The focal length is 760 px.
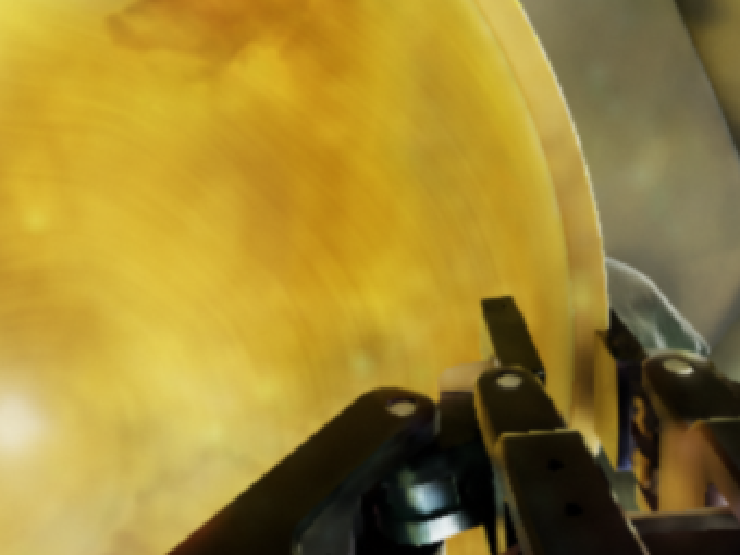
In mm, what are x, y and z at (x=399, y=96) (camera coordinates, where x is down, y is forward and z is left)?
(-54, 221, -9)

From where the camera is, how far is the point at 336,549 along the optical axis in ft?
0.339

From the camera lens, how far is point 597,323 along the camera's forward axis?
0.146 meters

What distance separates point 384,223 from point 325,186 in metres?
0.027

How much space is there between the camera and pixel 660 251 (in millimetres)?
549

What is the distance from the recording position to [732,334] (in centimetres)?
62.5

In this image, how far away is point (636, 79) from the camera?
500mm

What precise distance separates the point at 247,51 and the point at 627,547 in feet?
0.683

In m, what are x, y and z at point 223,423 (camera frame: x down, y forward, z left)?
(0.053, 0.291, 0.053)

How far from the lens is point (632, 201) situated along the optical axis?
1.714 feet

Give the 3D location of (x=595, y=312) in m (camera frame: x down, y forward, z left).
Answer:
(0.007, 0.145, -0.043)

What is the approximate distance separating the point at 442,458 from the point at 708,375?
0.146 feet

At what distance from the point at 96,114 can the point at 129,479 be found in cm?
13.3

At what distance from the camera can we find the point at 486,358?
0.534 ft

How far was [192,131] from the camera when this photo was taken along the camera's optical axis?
0.900ft

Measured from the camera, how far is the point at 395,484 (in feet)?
0.389

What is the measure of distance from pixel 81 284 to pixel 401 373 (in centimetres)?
13.3
